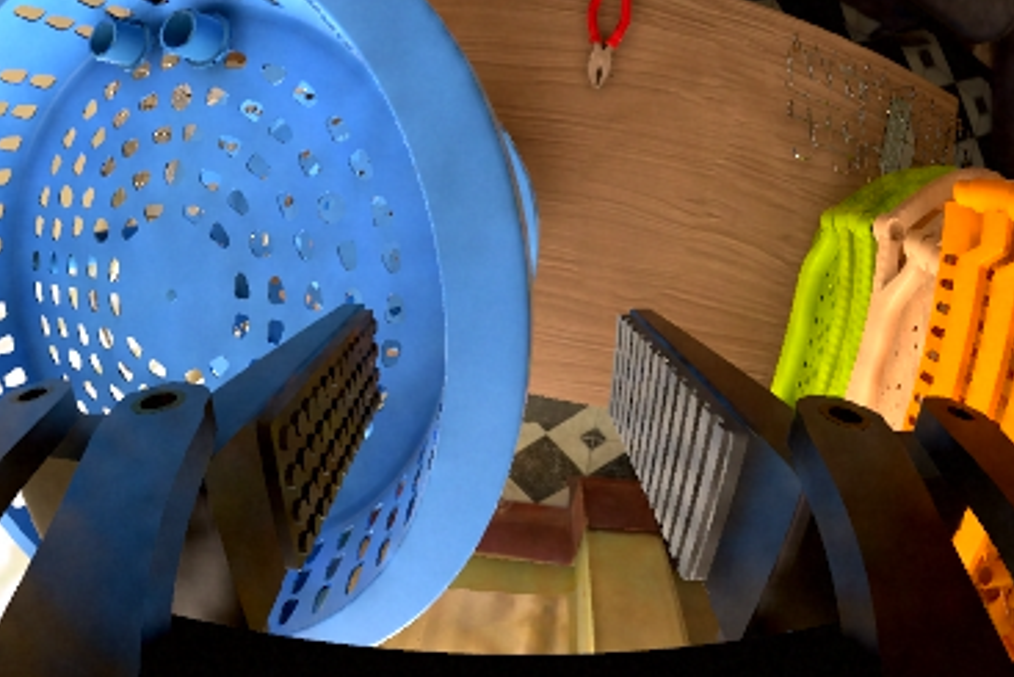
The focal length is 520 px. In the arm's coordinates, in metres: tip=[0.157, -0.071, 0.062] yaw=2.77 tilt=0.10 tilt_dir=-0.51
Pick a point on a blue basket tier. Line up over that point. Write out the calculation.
Blue basket tier: at (462, 244)
Going straight down, the gripper lands at: (499, 348)
Gap right in the image: about -0.008 m
Gap up in the image: about 0.023 m
Image right, in the arm's axes = (cos(yaw), sin(yaw)) = (cos(2.77), sin(2.77)) = (-0.932, 0.363)
Image up, in the arm's axes = (-sin(yaw), cos(yaw)) = (-0.363, -0.932)
Move = gap right * image right + gap up * image up = -0.008 * (-0.932, 0.363) + 0.023 * (-0.363, -0.932) = (-0.001, -0.024) m
Goal = tip + move = (0.157, -0.071) + (-0.001, -0.024) = (0.156, -0.095) m
Distance to move = sqrt((-0.001)^2 + (-0.024)^2) = 0.024 m
Lined up already (within 0.02 m)? 0.024 >= 0.02, so no
